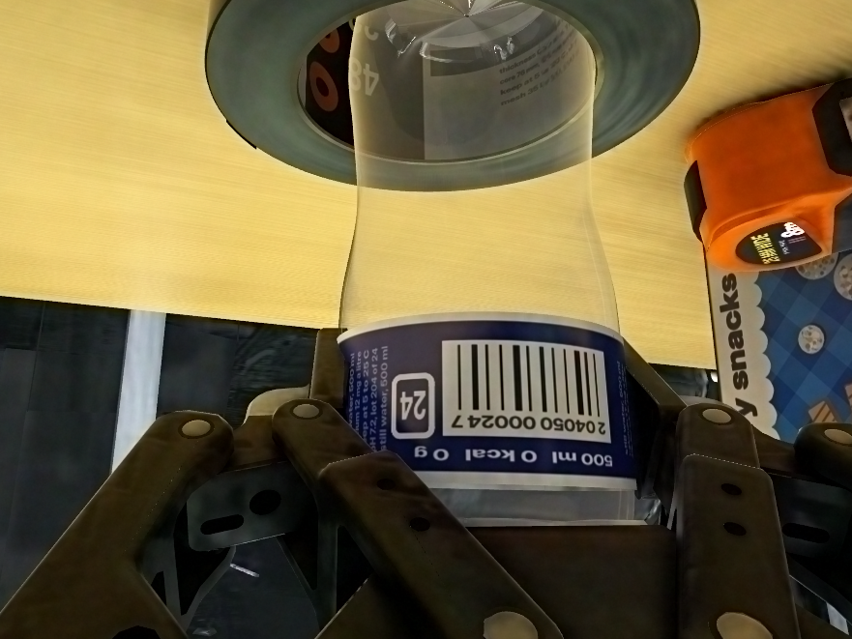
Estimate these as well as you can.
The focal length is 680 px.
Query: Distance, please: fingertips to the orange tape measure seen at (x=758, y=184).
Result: about 165 mm
